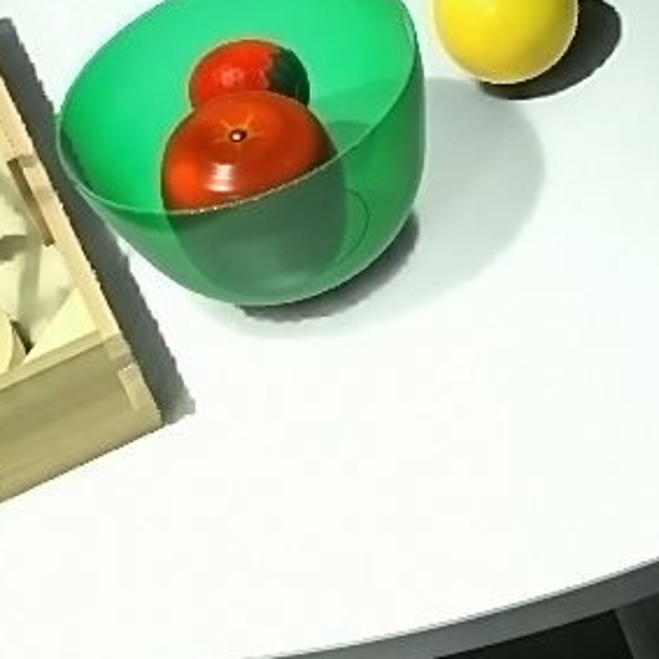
Measure how far the point at (485, 578) and the yellow fruit at (483, 29) are from each other. Answer: 0.27 m
How much is the distance from the point at (359, 376) to the point at (443, 38)? Answer: 0.16 m
At what distance from the camera does the point at (455, 648) appear? Answer: 1.71 m
Say the depth of the yellow fruit at (483, 29). Answer: 1.89 m
What's the camera's distance to the point at (296, 175)? Answer: 1.82 m
